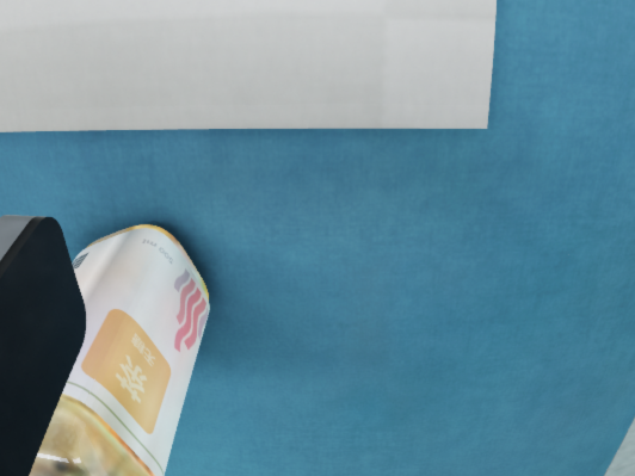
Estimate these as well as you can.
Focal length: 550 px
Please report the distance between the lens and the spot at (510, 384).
32.5 cm
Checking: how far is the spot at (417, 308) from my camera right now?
29.4 cm
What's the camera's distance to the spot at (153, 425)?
19.1 cm
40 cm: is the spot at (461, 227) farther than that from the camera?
nope
